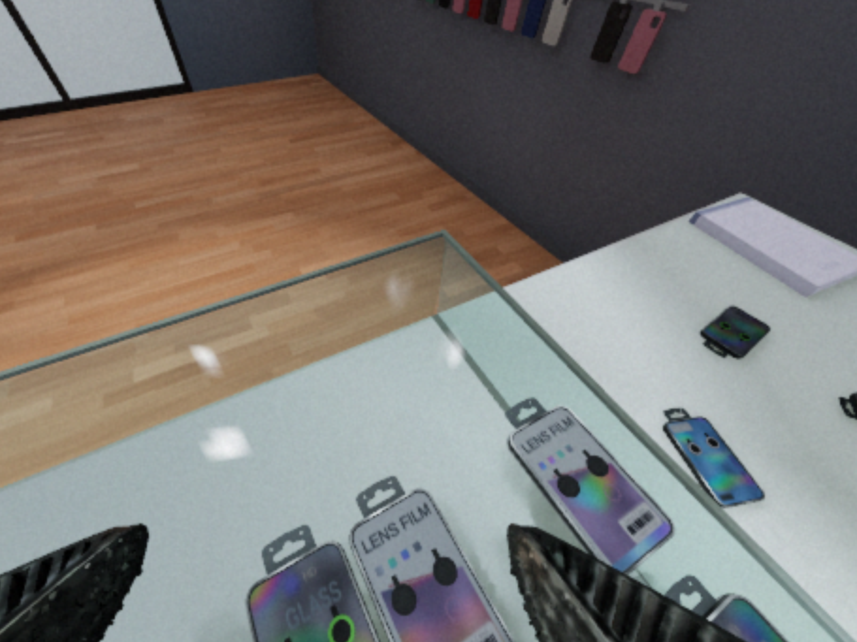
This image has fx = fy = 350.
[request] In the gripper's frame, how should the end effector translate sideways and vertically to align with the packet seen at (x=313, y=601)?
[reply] Left 0.9 inches; down 4.8 inches.
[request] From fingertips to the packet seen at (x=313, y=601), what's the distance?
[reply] Approximately 5.4 inches.
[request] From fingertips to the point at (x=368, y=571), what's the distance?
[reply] Approximately 5.3 inches.
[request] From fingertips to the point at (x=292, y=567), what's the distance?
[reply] Approximately 5.5 inches.
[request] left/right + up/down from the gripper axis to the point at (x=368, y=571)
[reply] Right 0.2 inches; down 4.5 inches.
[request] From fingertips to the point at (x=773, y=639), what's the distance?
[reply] Approximately 9.9 inches.
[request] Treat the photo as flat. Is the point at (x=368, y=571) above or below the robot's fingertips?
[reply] Below.
